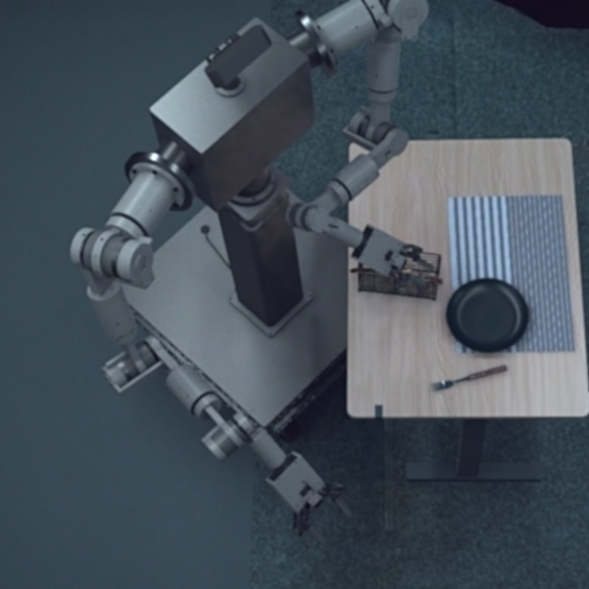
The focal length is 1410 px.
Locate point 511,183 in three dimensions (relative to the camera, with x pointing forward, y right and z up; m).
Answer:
(3.777, 0.580, 0.297)

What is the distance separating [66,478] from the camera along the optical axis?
13.812 ft

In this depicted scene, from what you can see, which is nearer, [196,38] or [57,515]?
[57,515]

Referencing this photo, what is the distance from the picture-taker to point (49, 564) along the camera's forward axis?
13.451 feet

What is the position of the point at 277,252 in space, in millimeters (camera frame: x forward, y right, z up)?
(3589, -43, 106)

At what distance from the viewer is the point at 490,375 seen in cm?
354.3

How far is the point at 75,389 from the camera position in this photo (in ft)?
14.208

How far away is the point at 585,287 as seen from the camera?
171.82 inches

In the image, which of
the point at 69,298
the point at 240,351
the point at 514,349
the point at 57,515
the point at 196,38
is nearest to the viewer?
the point at 514,349

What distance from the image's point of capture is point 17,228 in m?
4.588

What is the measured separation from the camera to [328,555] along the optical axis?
4.057 m

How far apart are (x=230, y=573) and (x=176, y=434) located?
459mm

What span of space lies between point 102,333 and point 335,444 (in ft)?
2.677

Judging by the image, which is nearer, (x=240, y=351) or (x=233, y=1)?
(x=240, y=351)

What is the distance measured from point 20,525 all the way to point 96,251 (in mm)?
1553

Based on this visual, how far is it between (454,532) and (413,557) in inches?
5.44

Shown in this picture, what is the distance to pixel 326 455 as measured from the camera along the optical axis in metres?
4.187
